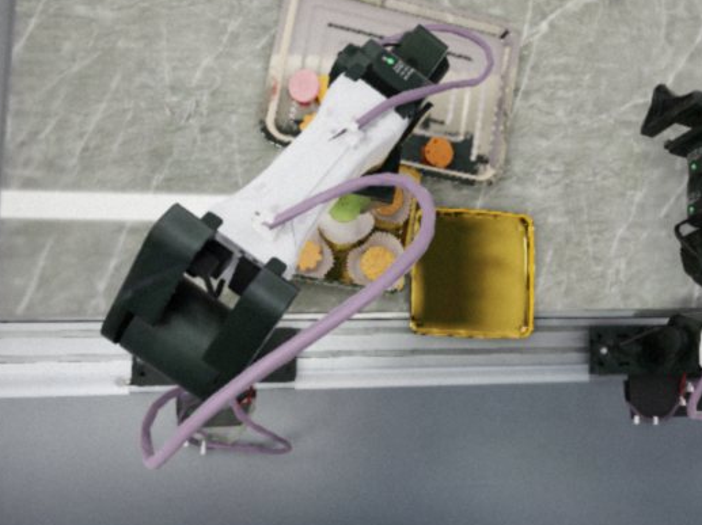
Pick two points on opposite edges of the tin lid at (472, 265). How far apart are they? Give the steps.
Real size: about 18.2 cm
Edge pixels: (470, 337), (474, 209)
Size in the image = sqrt((474 - 470)^2 + (337 - 209)^2) = 128 px
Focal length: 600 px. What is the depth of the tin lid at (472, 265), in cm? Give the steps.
Depth = focal length * real size / size in the image = 600 * 18.2 / 128 = 85.3 cm
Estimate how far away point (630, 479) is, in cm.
86.1
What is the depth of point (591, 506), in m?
0.846
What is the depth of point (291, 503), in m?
0.773
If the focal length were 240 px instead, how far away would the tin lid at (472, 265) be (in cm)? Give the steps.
Depth = focal length * real size / size in the image = 240 * 18.2 / 128 = 34.1 cm
